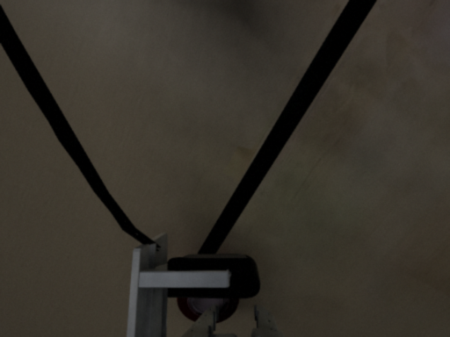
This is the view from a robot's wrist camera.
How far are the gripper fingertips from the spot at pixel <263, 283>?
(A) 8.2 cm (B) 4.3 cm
B
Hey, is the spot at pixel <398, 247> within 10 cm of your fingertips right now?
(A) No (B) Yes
A
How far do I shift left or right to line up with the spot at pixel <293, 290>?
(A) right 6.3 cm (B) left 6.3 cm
A
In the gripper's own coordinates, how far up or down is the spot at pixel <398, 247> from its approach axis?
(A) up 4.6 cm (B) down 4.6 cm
A
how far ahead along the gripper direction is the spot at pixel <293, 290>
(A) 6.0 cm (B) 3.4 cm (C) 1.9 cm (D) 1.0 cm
B
